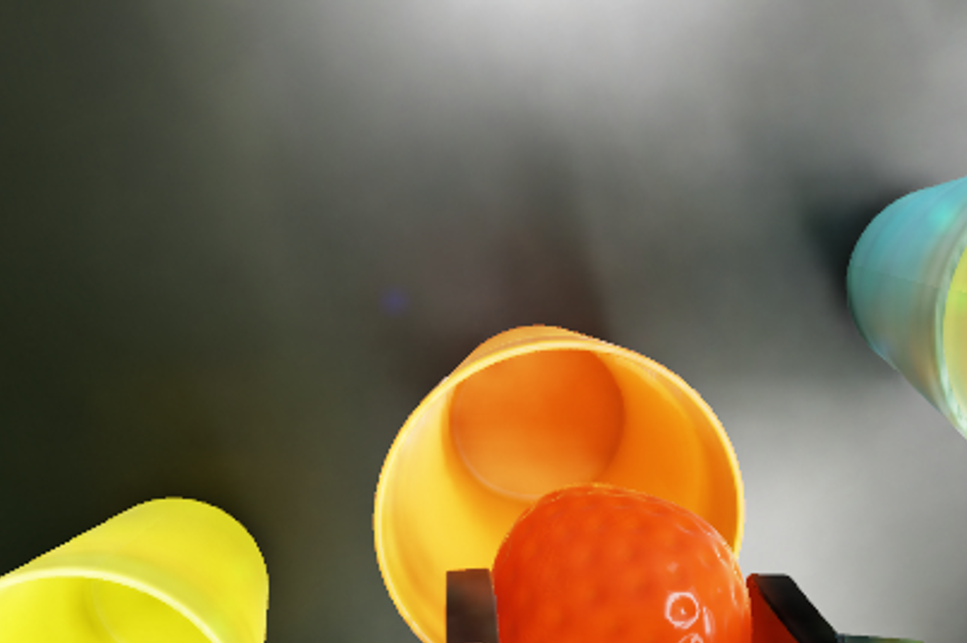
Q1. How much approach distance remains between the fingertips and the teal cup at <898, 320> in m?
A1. I'd say 0.079 m.

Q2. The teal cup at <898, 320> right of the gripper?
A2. Yes

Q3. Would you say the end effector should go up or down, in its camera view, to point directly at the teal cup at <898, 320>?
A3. Up, in the camera frame.

